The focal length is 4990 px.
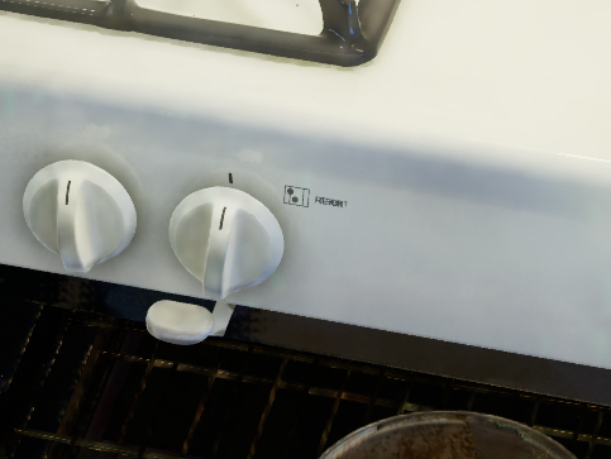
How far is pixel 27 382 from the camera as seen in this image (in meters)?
2.786

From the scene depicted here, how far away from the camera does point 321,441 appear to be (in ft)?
9.545

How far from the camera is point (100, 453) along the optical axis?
312.6 cm

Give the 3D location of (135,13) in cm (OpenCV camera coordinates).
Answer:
(-8.5, -10.9, 251.0)

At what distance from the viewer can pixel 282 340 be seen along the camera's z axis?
258.5cm

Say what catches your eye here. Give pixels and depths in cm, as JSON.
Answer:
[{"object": "burner grate", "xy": [373, 17], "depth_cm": 251.0}]

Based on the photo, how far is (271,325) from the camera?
2.580m

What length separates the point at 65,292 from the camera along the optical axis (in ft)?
8.536

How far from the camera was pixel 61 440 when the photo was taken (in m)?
2.755

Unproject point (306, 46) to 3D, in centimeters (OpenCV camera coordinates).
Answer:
(0.1, -9.1, 249.2)

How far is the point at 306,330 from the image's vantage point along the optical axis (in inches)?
101.44
